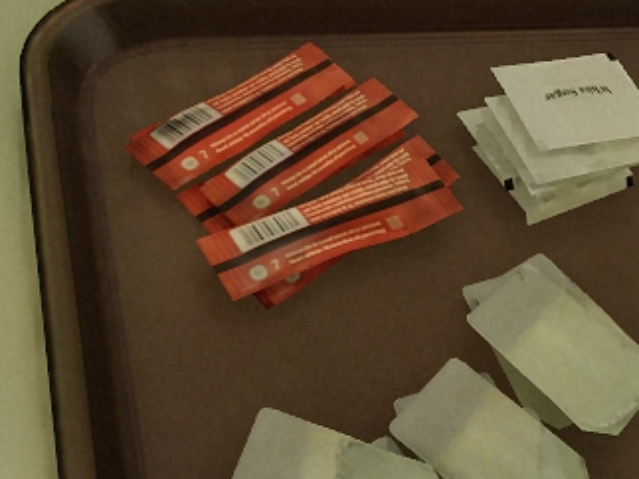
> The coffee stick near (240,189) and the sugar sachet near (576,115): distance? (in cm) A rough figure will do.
About 13 centimetres.
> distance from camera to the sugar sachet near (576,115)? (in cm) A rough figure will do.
About 35 centimetres.
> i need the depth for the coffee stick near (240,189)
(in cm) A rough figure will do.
About 33 centimetres.
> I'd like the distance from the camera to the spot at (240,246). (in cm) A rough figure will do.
About 31 centimetres.
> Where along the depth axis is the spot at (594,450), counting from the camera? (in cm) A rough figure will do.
About 31 centimetres.
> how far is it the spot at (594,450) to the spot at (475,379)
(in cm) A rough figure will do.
About 5 centimetres.
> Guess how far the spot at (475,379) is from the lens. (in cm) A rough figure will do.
About 29 centimetres.
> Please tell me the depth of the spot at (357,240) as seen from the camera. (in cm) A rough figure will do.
About 32 centimetres.
